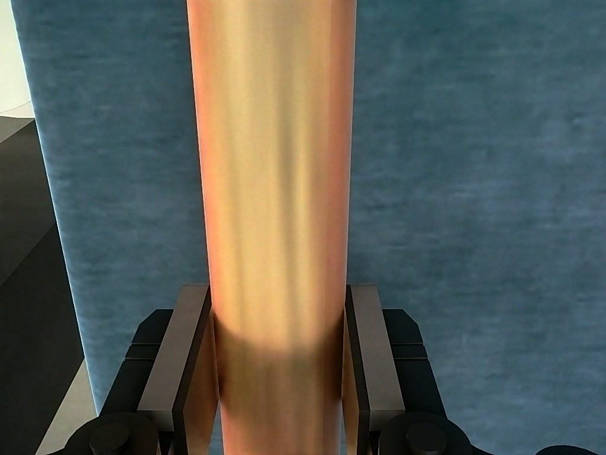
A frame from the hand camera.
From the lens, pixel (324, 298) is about 100 millimetres away.
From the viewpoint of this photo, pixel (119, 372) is 97 millimetres away.
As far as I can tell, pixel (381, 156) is 145 millimetres from the camera.
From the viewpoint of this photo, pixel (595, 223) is 153 millimetres away.
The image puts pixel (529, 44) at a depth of 133 millimetres.
